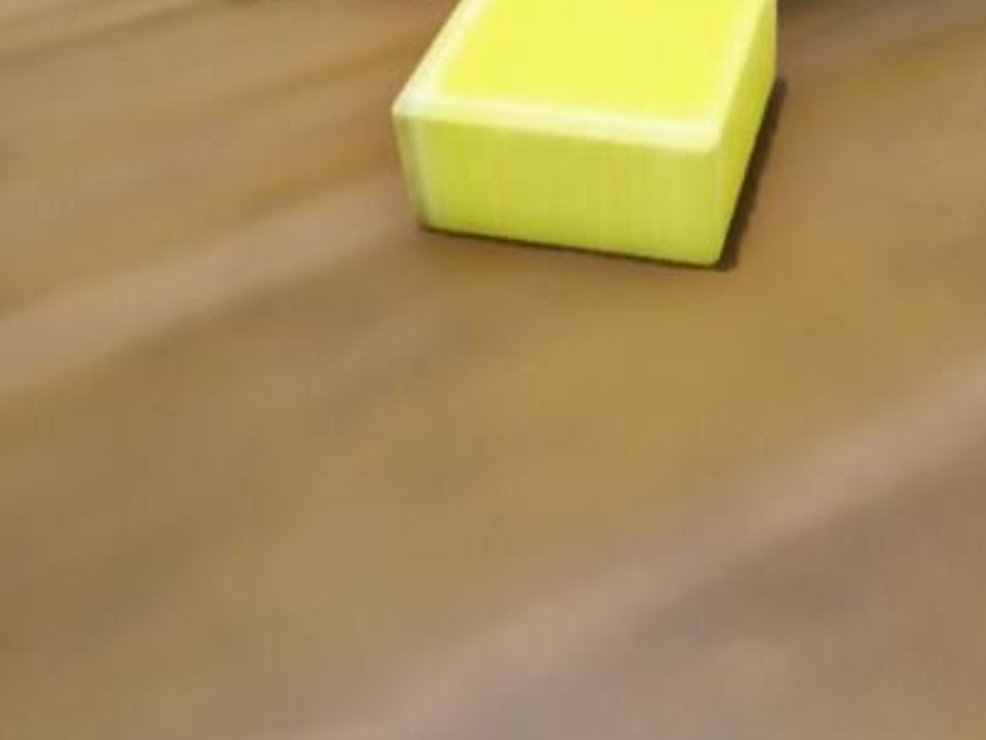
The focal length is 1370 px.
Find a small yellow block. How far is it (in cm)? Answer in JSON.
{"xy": [545, 102], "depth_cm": 12.0}
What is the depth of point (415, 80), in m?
0.123
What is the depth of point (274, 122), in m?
0.144
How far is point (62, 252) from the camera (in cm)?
12.9
